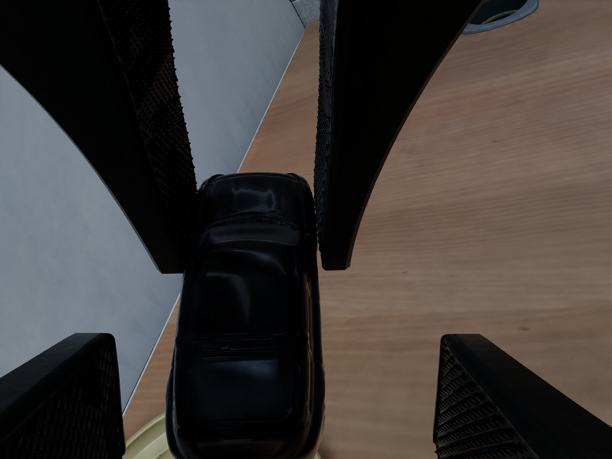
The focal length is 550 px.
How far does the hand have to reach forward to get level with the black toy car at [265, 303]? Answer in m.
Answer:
0.010 m forward.
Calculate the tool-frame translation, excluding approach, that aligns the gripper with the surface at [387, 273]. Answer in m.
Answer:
To line the gripper up with the surface at [387, 273] in its own frame, it should move 0.053 m right and 0.084 m down.
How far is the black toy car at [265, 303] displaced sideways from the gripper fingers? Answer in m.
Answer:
Roughly 0.004 m left.
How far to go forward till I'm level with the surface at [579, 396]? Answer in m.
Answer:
0.126 m from the fingertips.
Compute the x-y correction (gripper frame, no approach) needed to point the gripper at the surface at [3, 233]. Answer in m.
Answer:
Move the gripper 0.167 m left and 0.052 m down.
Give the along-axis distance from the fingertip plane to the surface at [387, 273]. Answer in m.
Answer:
Approx. 0.233 m.
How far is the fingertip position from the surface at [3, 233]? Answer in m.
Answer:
0.279 m, roughly.
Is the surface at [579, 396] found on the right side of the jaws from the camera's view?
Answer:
Yes.
